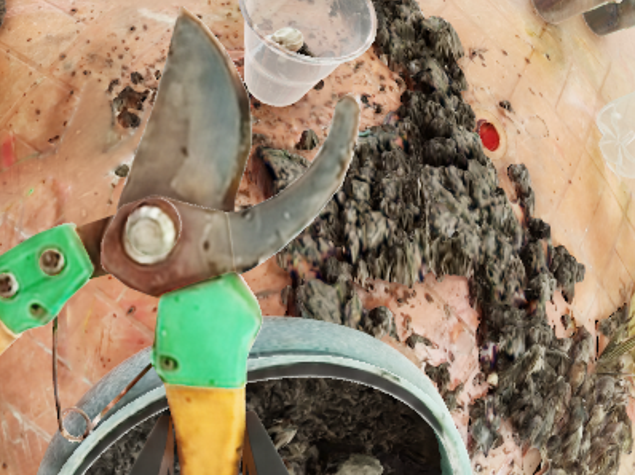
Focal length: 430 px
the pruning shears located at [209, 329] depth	0.100 metres
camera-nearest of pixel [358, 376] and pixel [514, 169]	Pixel [358, 376]
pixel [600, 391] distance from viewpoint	0.324 metres
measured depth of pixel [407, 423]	0.239 metres
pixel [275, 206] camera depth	0.106 metres
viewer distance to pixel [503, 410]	0.313 metres
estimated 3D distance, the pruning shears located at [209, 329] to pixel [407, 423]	0.183 metres
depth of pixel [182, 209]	0.101 metres
